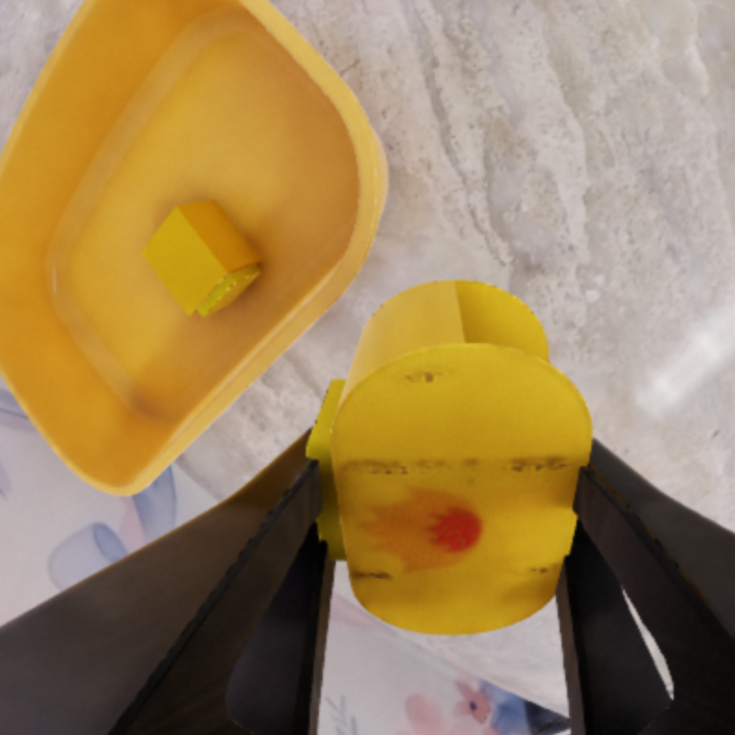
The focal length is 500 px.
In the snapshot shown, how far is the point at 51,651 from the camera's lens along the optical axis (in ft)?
0.10

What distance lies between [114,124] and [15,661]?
0.859 feet

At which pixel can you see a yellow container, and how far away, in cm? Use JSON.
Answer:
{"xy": [114, 390], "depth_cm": 28.7}

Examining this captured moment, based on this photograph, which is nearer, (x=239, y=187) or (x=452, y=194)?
(x=452, y=194)

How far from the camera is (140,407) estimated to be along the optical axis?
29.1 cm

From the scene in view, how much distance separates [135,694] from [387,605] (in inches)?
2.55

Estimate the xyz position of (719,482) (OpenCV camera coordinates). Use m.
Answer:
(0.181, 0.068, 0.213)

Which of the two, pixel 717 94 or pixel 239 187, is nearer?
pixel 717 94

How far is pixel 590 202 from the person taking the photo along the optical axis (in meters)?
0.18

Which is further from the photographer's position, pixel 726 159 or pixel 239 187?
pixel 239 187

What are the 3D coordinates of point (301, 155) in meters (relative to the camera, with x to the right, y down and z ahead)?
(-0.031, -0.092, 0.206)

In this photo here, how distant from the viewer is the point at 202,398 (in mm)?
269

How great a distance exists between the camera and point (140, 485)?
0.742 feet

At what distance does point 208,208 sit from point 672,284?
0.21 m

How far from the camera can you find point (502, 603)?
0.277ft

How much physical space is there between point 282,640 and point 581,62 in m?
0.21

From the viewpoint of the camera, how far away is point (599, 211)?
18.2cm

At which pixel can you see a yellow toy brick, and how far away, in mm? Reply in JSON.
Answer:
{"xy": [459, 541], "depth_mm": 78}

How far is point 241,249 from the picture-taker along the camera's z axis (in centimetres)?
22.1
